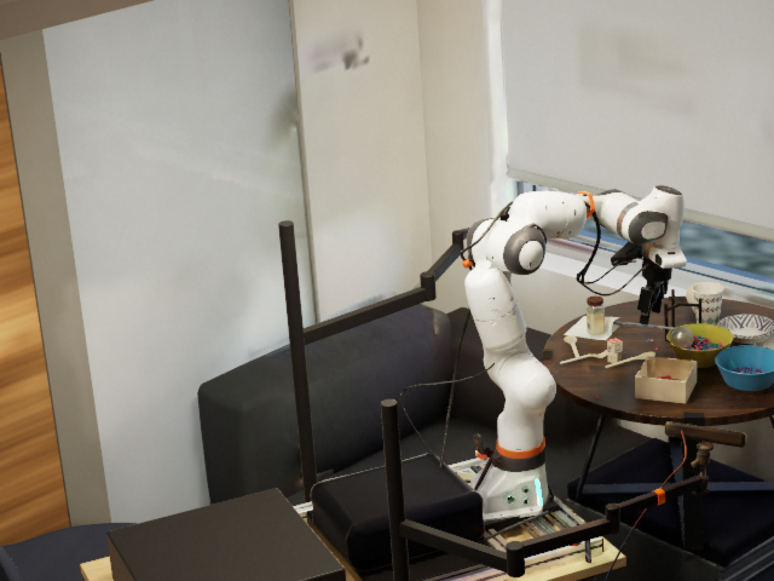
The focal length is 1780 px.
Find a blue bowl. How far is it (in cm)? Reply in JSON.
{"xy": [756, 354], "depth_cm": 467.3}
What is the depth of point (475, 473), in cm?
453.0
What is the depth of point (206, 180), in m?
5.51
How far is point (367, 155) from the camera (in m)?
6.03
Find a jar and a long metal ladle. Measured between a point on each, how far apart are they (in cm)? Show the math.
Jar: pixel (595, 327), depth ~ 493.8 cm
Long metal ladle: pixel (682, 334), depth ~ 476.0 cm
Offset in the image plane ~ 21.2 cm
Depth offset = 493.8 - 476.0 = 17.8 cm
Straight-line distance = sqrt(offset in the image plane**2 + depth offset**2) = sqrt(21.2**2 + 17.8**2) = 27.7 cm
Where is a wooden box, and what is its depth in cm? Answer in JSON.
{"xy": [685, 380], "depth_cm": 452.3}
